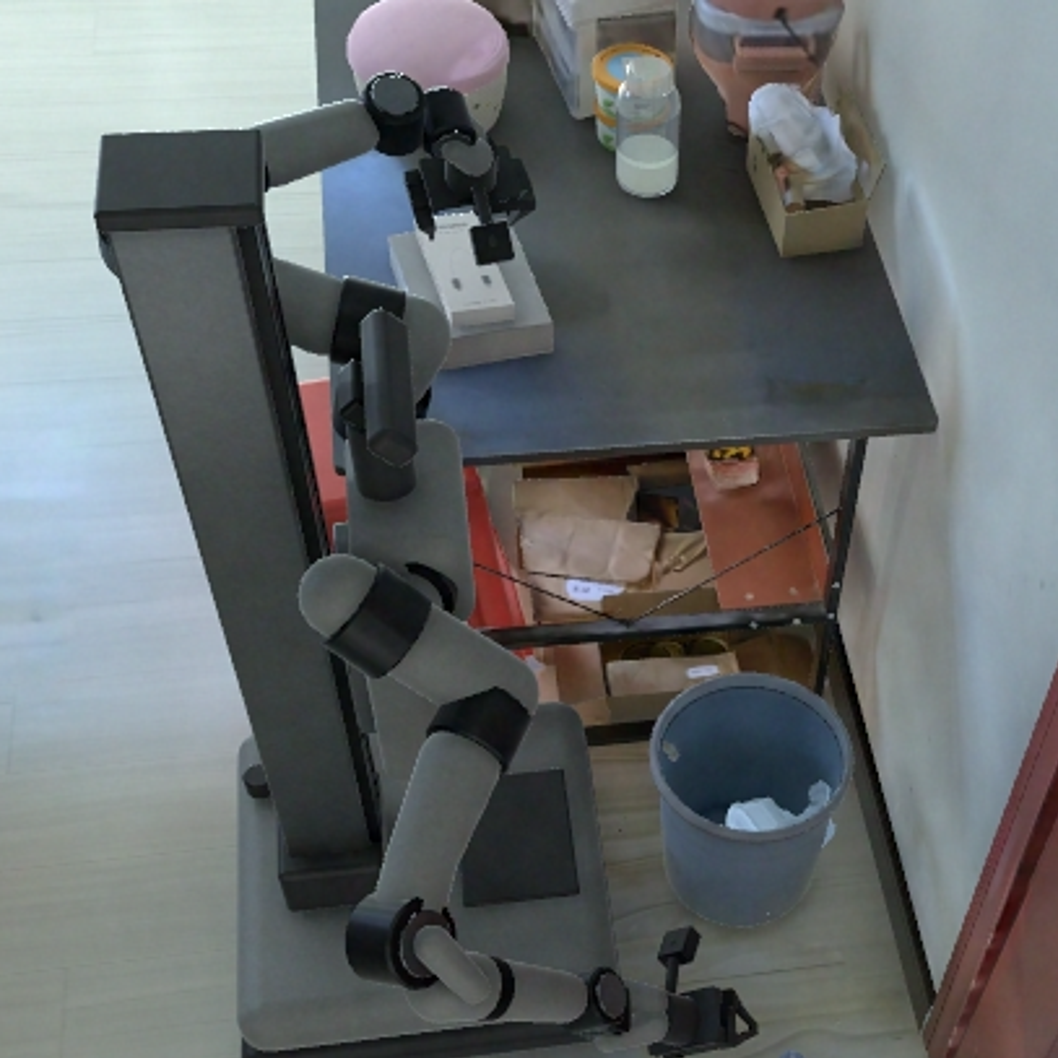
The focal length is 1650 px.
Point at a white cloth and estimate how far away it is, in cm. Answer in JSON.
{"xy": [791, 146], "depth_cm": 209.7}
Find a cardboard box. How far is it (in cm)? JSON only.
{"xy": [799, 240], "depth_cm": 210.4}
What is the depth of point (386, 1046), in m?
2.098
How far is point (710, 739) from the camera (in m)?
2.345
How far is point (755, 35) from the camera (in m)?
2.133
